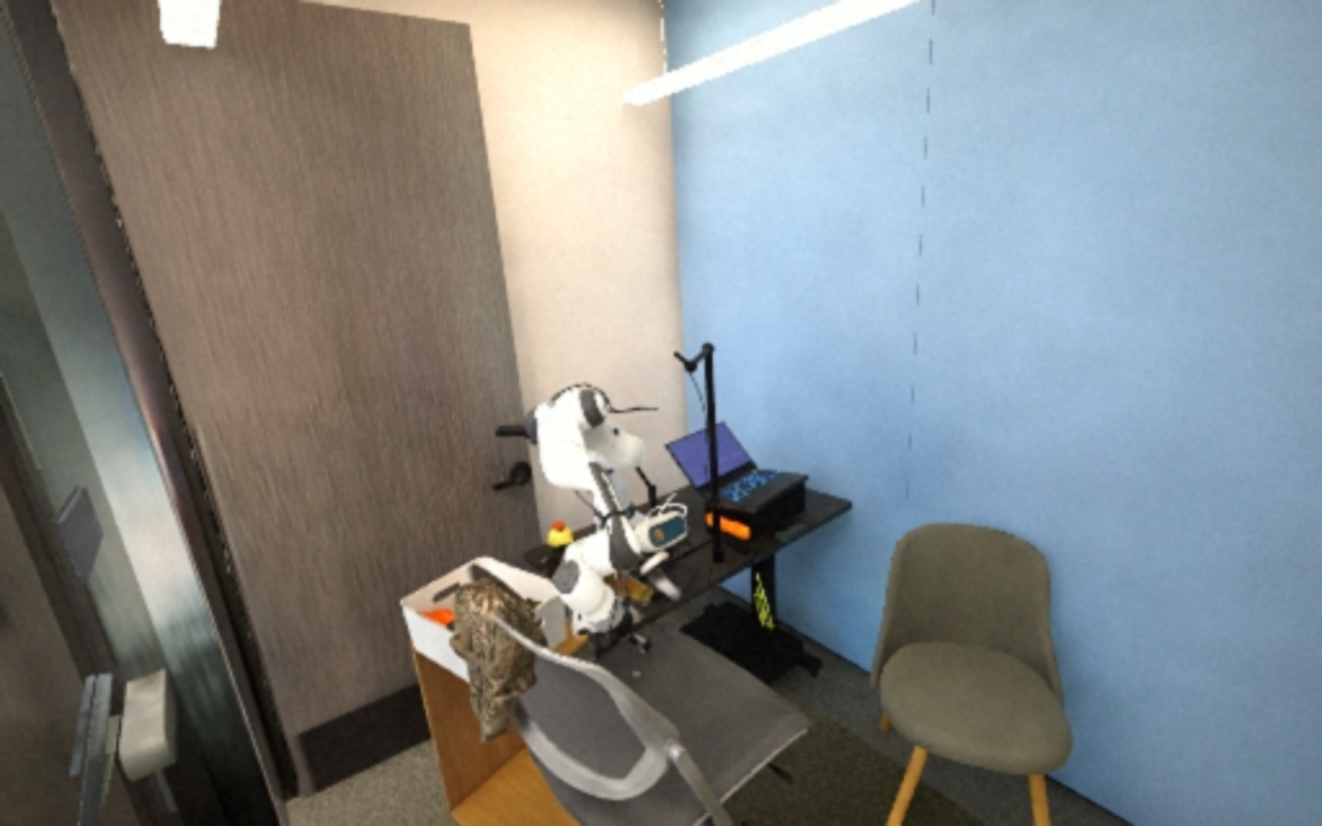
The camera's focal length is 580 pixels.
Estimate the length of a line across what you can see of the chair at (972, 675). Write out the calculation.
True size ~ 68.2 cm
Edges: (972, 524), (972, 766)
Apparent size = 766 - 524 = 242 px
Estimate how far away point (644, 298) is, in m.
2.622
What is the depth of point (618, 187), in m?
2.437
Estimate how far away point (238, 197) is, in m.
1.567
